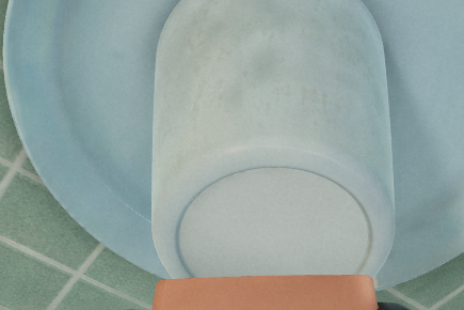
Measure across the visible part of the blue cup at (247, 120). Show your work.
True size ≈ 6.0 cm
Opposite edges: (153, 120), (390, 120)
Size in pixels = 390 − 153 = 237 px
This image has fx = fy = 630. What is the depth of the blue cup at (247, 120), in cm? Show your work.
Distance = focal length × true size ÷ size in pixels = 630 × 6.0 ÷ 237 = 15.9 cm
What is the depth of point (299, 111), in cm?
13.5
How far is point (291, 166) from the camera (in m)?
0.130
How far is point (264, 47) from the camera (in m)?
0.152
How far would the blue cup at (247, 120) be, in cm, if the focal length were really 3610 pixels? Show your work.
Distance = focal length × true size ÷ size in pixels = 3610 × 6.0 ÷ 237 = 91.4 cm
